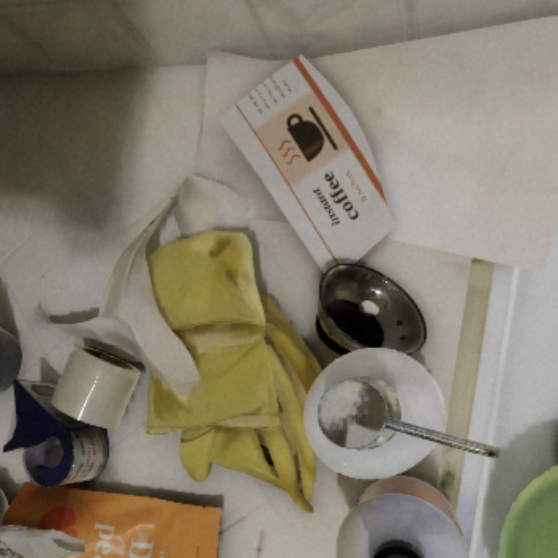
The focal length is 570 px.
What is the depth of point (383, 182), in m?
0.42
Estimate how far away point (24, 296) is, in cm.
53.8
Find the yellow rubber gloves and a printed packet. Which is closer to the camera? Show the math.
Yellow rubber gloves: pixel (256, 410), depth: about 38.2 cm
Printed packet: pixel (340, 176), depth: about 42.6 cm
Compare the depths: 38.2 < 42.6
Answer: yellow rubber gloves
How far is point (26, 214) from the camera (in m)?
0.55
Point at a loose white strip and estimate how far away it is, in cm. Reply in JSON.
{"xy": [124, 307], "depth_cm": 42.0}
